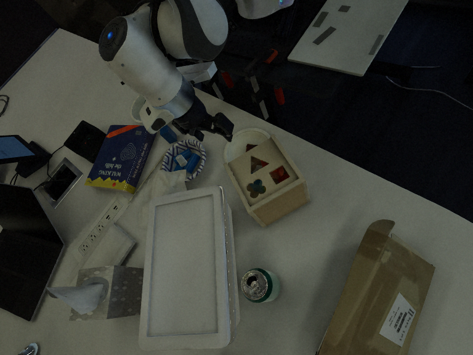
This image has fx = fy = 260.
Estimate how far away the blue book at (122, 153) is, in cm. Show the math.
Physical span ≈ 24.4 cm
Edge pixels: (108, 190), (133, 125)
Span in the image = √((133 − 108)² + (190 − 125)²) = 70 px
Distance = focal length × physical span ÷ span in the image = 260 × 24.4 ÷ 70 = 90.6 cm
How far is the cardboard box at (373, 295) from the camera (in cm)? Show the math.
Physical span ≈ 13.9 cm
Edge pixels: (345, 284), (419, 314)
Span in the image = √((419 − 345)² + (314 − 284)²) = 80 px
Distance = focal length × physical span ÷ span in the image = 260 × 13.9 ÷ 80 = 45.2 cm
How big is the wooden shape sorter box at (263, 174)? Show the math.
Physical span ≈ 18.7 cm
Edge pixels: (249, 150), (287, 214)
Span in the image = √((287 − 249)² + (214 − 150)²) = 74 px
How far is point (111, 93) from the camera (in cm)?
111.0
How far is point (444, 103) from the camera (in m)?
1.384
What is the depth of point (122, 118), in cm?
102.2
